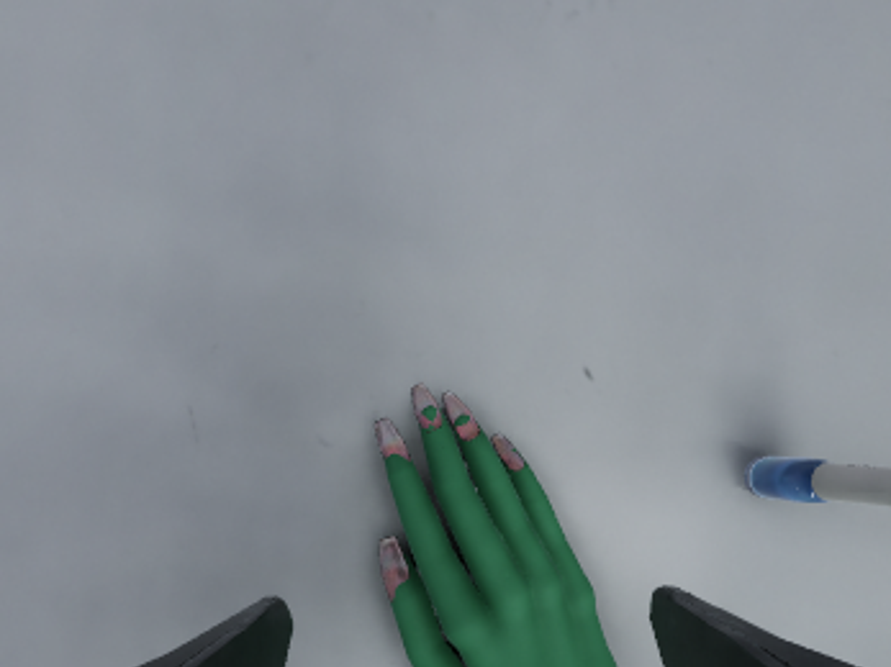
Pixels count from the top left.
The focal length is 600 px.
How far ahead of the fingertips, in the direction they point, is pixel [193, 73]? 23.7cm.
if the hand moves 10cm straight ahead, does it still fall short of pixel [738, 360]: Yes.
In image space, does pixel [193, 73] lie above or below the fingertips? Above.
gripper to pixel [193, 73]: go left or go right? Left.
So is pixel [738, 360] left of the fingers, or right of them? Right.
